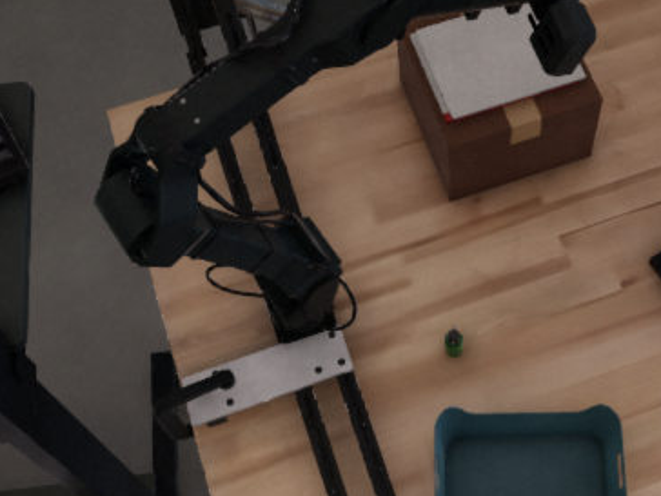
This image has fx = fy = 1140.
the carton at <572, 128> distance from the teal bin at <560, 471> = 0.39 metres
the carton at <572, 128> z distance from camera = 1.30 metres
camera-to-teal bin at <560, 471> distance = 1.20 metres
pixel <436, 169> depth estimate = 1.38 metres
